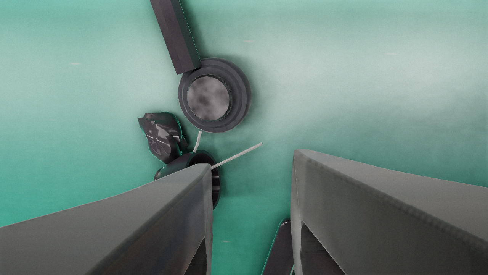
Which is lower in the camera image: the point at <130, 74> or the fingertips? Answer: the fingertips
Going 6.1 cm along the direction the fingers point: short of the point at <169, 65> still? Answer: no
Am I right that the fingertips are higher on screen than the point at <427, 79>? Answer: no
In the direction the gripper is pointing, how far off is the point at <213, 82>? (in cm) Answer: 1.7 cm
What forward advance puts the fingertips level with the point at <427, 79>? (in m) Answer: 0.019 m
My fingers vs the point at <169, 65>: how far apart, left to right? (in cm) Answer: 1.8 cm to the left
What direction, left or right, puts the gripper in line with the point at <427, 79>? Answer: right
